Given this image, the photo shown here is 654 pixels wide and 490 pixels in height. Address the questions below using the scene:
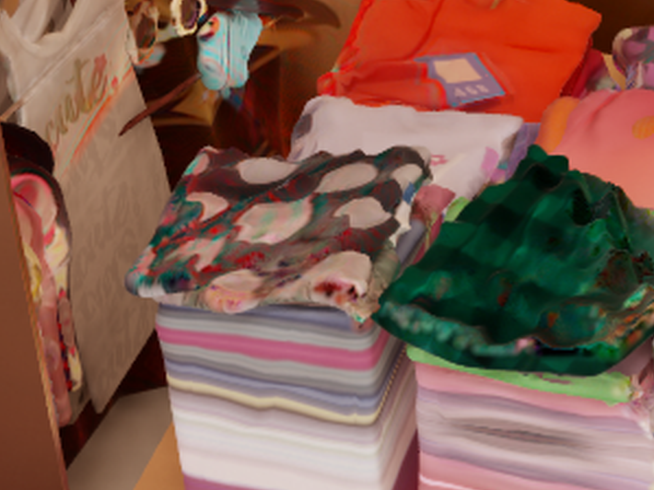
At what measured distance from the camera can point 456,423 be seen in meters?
3.138

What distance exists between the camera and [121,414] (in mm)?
4422

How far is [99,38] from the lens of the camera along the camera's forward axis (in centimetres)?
395.2

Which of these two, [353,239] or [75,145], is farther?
[75,145]

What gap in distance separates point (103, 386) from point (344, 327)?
1042 millimetres

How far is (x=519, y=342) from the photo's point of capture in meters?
3.037

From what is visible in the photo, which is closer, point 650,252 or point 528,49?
point 650,252

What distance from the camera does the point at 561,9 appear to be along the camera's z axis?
12.155 feet

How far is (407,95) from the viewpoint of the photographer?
11.834 ft

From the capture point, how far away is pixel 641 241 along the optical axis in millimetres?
3120

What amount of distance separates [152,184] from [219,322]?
0.972 meters

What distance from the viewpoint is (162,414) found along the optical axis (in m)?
4.416

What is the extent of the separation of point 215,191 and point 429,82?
1.374ft

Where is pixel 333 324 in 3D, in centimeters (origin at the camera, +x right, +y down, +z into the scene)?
(0.5, 6.0, 311.9)

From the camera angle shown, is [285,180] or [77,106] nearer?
[285,180]

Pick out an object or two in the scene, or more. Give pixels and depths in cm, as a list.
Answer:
- black polka dot shirt [305,215]: 316.6 cm
- green plaid shirt [528,278]: 308.3 cm

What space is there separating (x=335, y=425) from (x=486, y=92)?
0.493 meters

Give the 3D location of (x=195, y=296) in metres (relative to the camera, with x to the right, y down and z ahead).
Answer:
(-0.098, 0.039, 3.136)
